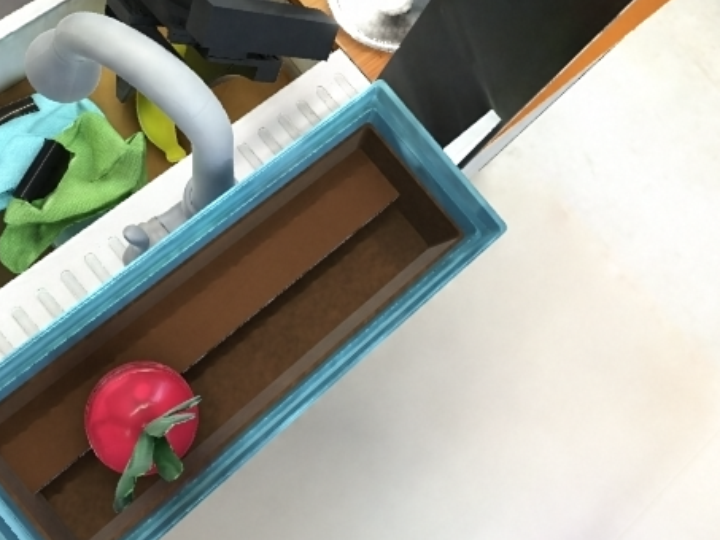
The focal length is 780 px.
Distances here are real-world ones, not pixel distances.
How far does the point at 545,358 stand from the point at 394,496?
1.009 feet

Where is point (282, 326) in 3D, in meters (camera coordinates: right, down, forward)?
(-0.041, 0.030, 0.414)

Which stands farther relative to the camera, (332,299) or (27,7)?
(27,7)

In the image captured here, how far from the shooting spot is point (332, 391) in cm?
109.6

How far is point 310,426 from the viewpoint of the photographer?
107.8 centimetres

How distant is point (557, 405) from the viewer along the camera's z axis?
1166 millimetres

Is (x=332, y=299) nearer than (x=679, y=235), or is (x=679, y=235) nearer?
(x=332, y=299)

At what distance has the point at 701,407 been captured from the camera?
1219 mm

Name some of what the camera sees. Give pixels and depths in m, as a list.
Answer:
- green cloth (80, 167): 0.532 m
- red radish plant (151, 415): 0.331 m
- gray faucet (50, 59): 0.358 m

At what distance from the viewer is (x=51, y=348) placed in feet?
1.110

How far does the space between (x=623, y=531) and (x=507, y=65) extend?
914mm

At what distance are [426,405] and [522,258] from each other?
27.6cm

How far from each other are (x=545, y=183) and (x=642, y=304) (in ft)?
0.796

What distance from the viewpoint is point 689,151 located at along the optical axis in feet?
4.327

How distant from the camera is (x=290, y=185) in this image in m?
0.391

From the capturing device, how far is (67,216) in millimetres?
518

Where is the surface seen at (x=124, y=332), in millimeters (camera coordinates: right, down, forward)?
(-116, 31, 381)

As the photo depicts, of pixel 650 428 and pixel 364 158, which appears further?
pixel 650 428
